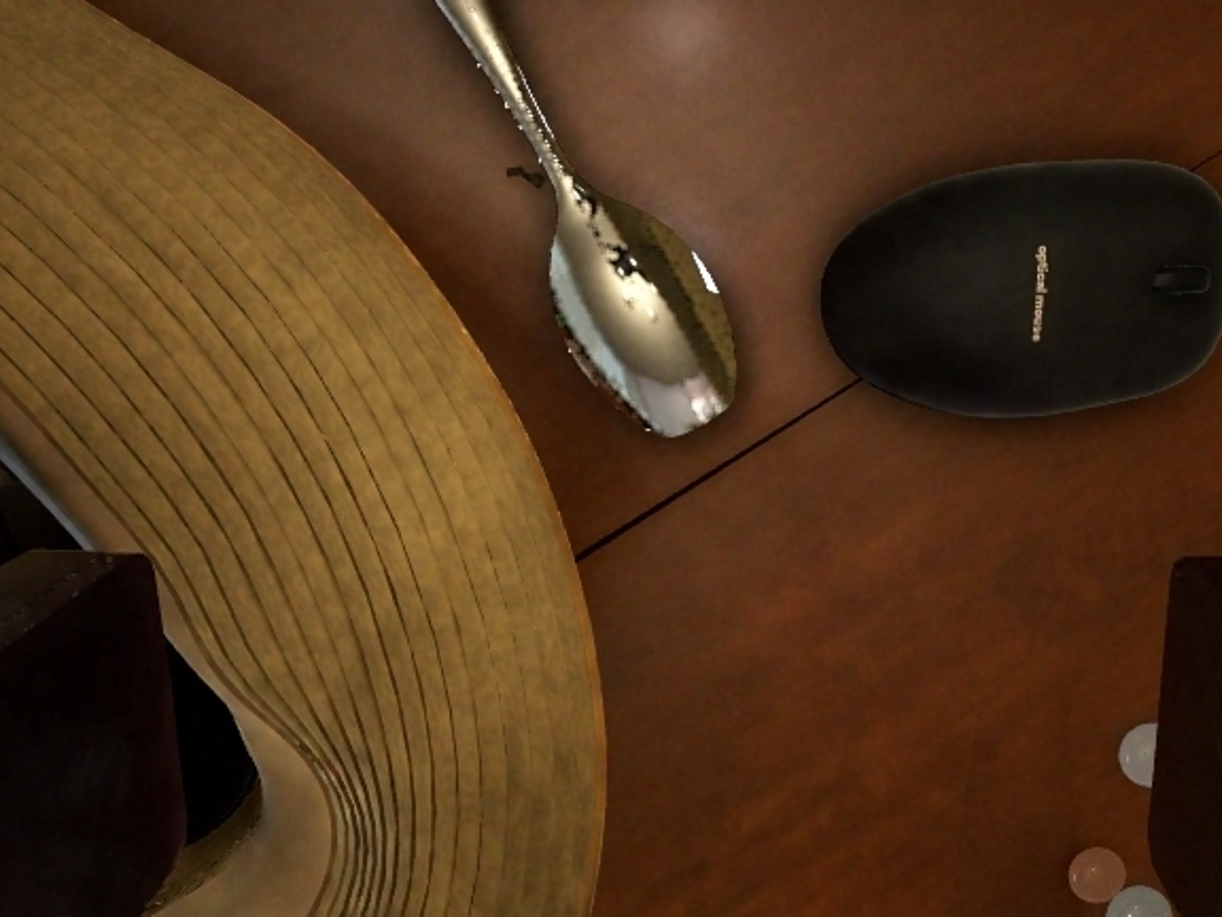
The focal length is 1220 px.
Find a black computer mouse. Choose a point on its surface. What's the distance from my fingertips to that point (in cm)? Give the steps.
Where the fingertips would meet: at (678, 659), depth: about 8.4 cm
Black computer mouse: at (1036, 304), depth: about 29.6 cm
Forward = object depth - fingertip depth = 29.6 - 8.4 = 21.2 cm
Right of the fingertips: about 7.4 cm
Down from the fingertips: about -5.1 cm
Total distance = sqrt(forward^2 + right^2 + down^2) = sqrt(21.2^2 + 7.4^2 + (-5.1)^2) = 23.0 cm
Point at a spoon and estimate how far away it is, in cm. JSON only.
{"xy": [646, 315], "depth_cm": 31.6}
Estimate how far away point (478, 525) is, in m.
0.202
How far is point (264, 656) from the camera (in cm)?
20.6
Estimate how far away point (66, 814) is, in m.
0.065
